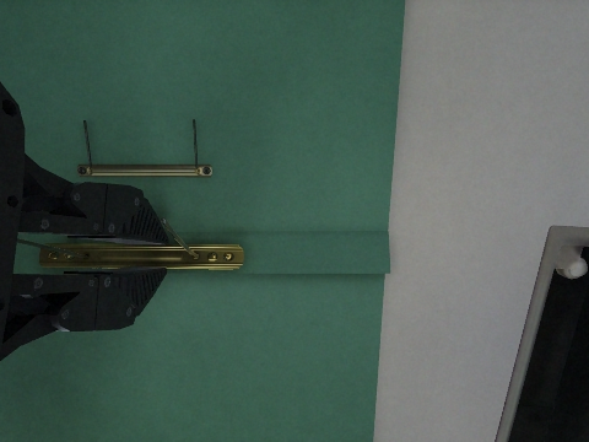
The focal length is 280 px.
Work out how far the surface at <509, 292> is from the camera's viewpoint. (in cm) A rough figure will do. 23
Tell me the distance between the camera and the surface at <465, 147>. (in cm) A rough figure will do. 21
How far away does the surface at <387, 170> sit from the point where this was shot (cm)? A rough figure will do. 21
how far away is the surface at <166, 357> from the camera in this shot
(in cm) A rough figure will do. 23
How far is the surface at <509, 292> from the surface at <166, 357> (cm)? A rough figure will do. 28
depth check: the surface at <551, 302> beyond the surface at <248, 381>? yes
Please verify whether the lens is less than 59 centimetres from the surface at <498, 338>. yes
